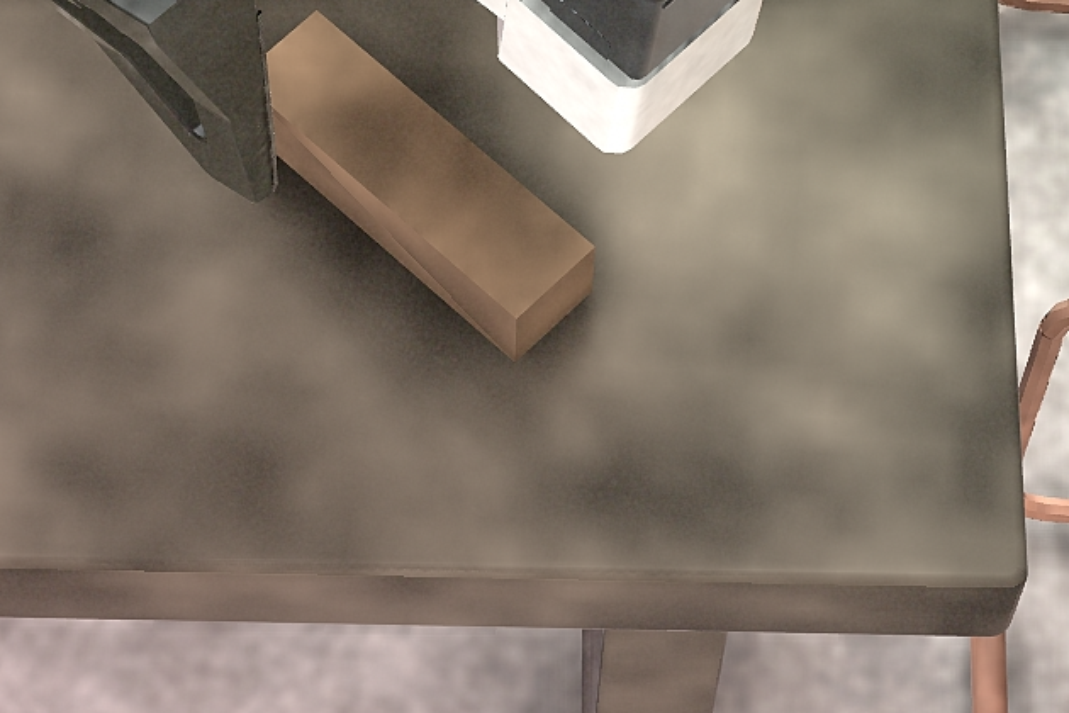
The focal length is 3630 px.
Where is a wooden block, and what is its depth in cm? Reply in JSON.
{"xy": [433, 201], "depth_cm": 64.5}
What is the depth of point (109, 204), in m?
0.67
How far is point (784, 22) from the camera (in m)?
0.68
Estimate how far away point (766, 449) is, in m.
0.64
